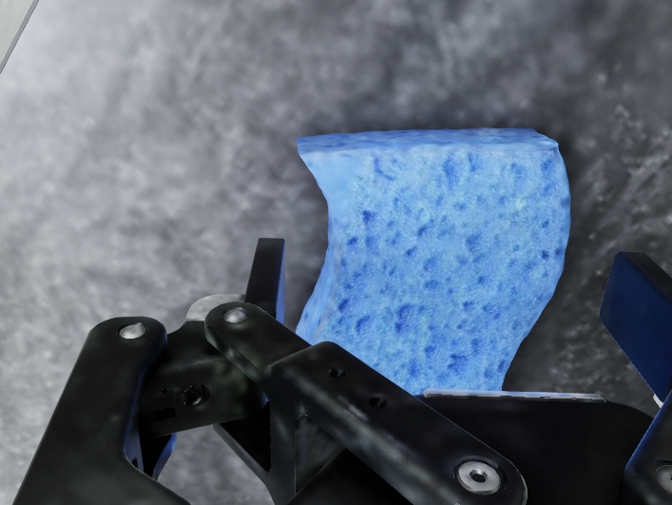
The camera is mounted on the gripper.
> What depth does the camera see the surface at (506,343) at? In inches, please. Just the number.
7.3
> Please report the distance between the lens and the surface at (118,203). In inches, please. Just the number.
7.6
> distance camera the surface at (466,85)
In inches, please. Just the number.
7.0
